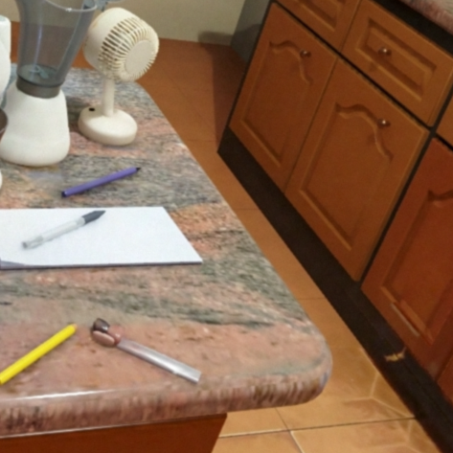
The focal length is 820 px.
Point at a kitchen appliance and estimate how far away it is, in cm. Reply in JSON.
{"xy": [29, 143], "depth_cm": 95.5}
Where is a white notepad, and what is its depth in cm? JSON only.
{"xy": [123, 244], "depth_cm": 86.6}
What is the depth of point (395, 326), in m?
2.118
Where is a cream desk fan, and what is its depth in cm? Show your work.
Position in the image: (103, 42)
Edge pixels: (95, 140), (129, 12)
Size in the image = sqrt((129 - 95)^2 + (140 - 12)^2) = 132 px
Actual size: about 17.0 cm
Depth = focal length * actual size / size in the image = 820 * 17.0 / 132 = 105.6 cm
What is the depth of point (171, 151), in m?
1.092
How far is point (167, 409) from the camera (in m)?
0.708
